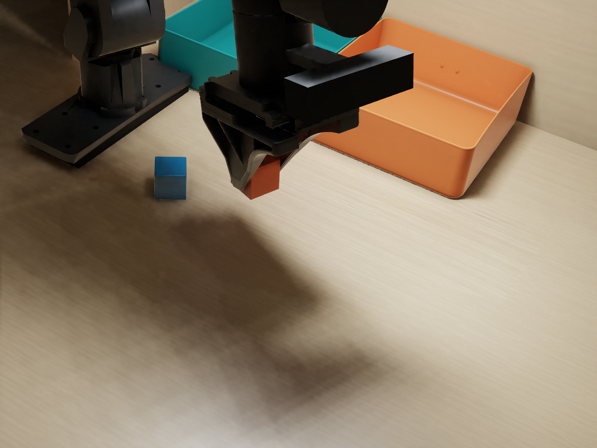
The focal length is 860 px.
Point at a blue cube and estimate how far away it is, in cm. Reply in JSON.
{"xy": [170, 185], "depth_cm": 80.5}
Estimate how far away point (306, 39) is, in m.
0.609
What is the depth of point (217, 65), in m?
0.916
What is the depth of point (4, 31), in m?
1.022
